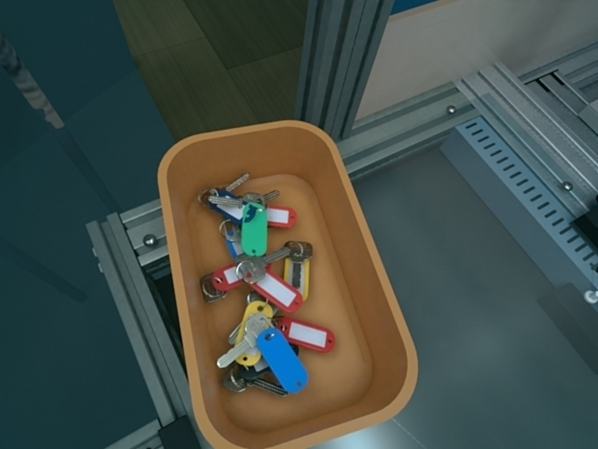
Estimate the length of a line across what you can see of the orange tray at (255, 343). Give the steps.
True size ≈ 24.9 cm
Opposite edges: (264, 123), (314, 445)
Size in pixels = √((314 − 264)² + (445 − 123)²) = 326 px
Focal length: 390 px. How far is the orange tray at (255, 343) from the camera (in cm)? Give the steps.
Depth = focal length × true size / size in pixels = 390 × 24.9 / 326 = 29.8 cm
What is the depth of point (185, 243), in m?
0.316
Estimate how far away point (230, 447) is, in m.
0.230
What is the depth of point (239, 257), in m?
0.313
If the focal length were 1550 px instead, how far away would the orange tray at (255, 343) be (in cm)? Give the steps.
Depth = focal length × true size / size in pixels = 1550 × 24.9 / 326 = 118.4 cm
